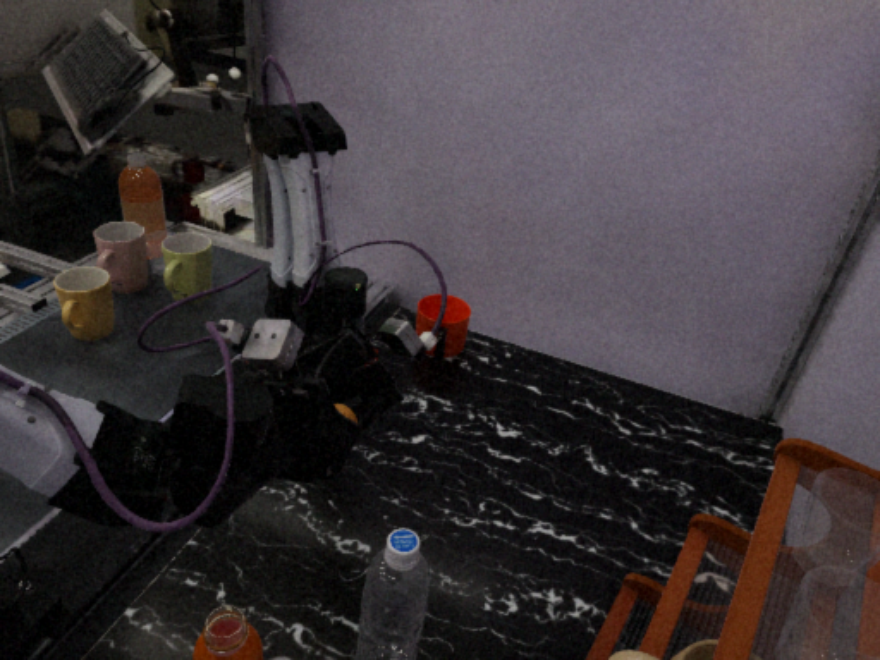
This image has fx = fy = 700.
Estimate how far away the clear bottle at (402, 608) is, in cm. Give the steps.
True size ≈ 6.2 cm
Edge pixels: (361, 602), (425, 612)
Apparent size = √((425 − 361)² + (612 − 602)²) = 65 px
Depth = focal length × true size / apparent size = 700 × 6.2 / 65 = 66.8 cm
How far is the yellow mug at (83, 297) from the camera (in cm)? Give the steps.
True size ≈ 12.2 cm
Edge pixels: (80, 266), (87, 340)
Apparent size = √((87 − 80)² + (340 − 266)²) = 74 px
Depth = focal length × true size / apparent size = 700 × 12.2 / 74 = 115.4 cm
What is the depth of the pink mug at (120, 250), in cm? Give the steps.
True size ≈ 13.2 cm
Edge pixels: (118, 222), (123, 293)
Apparent size = √((123 − 118)² + (293 − 222)²) = 71 px
Depth = focal length × true size / apparent size = 700 × 13.2 / 71 = 130.1 cm
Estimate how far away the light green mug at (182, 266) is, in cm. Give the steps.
True size ≈ 8.1 cm
Edge pixels: (165, 266), (211, 266)
Apparent size = 211 − 165 = 46 px
Depth = focal length × true size / apparent size = 700 × 8.1 / 46 = 123.3 cm
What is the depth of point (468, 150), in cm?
121.6
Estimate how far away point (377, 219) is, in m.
1.358
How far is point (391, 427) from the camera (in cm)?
106.3
